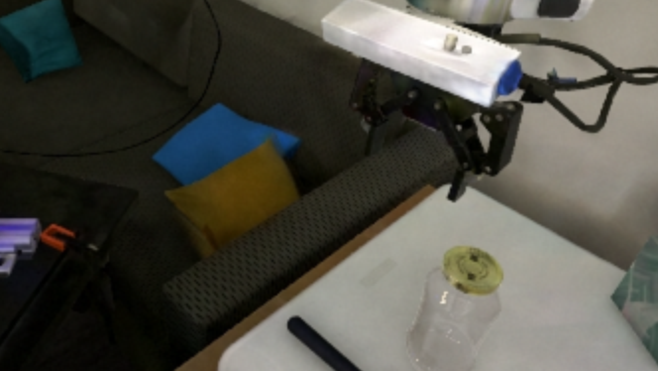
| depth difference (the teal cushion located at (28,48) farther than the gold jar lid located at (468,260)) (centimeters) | 92 |
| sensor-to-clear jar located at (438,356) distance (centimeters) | 70 |
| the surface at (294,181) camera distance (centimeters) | 119 |
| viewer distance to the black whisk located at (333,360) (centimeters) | 71 |
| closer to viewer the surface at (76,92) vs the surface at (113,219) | surface at (113,219) |
